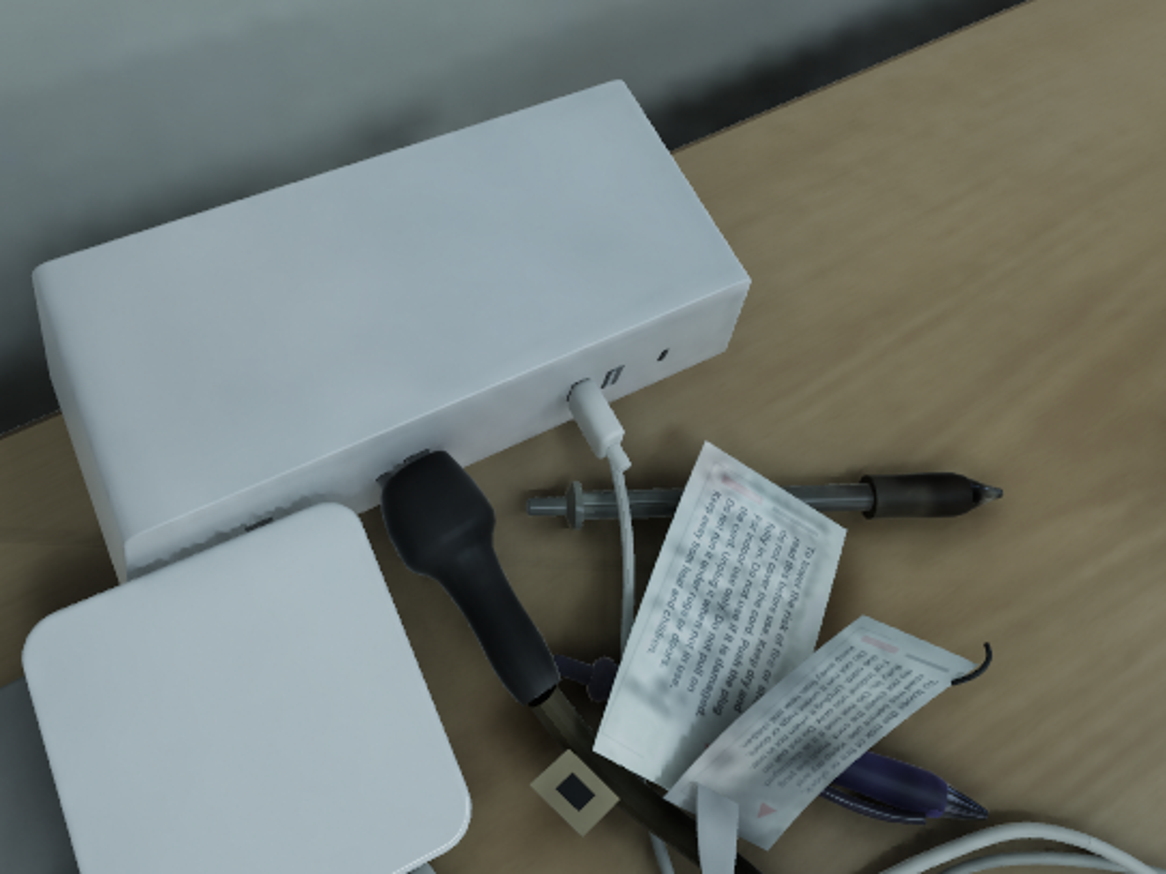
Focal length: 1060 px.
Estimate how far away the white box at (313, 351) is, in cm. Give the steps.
True size: about 16.9 cm
Edge pixels: (68, 430), (714, 224)
Apparent size = sqrt((714 - 68)^2 + (430 - 224)^2) = 678 px
Depth = focal length * true size / apparent size = 1060 * 16.9 / 678 = 26.4 cm
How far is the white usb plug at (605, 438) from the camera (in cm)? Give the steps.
True size: about 2.7 cm
Edge pixels: (574, 382), (624, 470)
Apparent size = sqrt((624 - 574)^2 + (470 - 382)^2) = 101 px
Depth = focal length * true size / apparent size = 1060 * 2.7 / 101 = 28.3 cm
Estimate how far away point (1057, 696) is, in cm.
30.5
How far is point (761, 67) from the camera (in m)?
0.61
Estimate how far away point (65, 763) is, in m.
0.23
